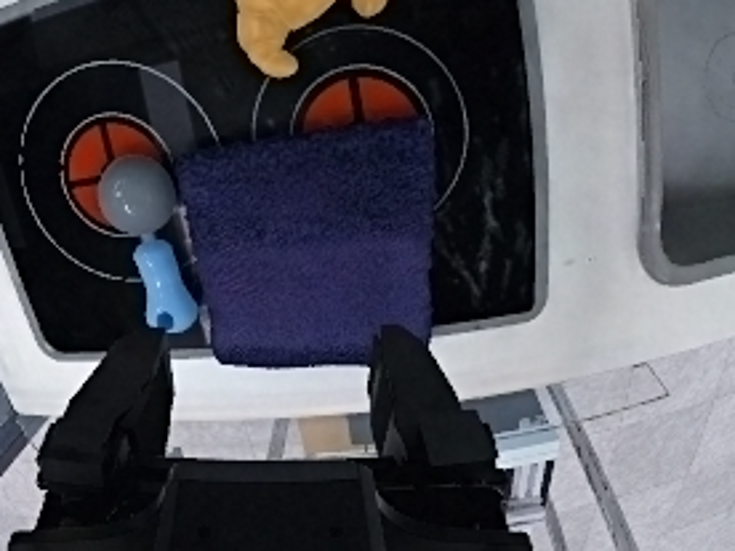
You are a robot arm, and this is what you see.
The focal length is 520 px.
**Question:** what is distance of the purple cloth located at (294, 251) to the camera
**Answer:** 0.218 meters

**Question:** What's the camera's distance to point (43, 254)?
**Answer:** 0.229 meters

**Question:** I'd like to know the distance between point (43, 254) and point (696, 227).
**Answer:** 0.362 meters

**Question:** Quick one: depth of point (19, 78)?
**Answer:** 0.189 meters

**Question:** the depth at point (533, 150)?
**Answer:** 0.215 meters

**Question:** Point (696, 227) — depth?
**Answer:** 0.271 meters

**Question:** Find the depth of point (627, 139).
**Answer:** 0.219 meters

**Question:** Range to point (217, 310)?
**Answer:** 0.225 meters

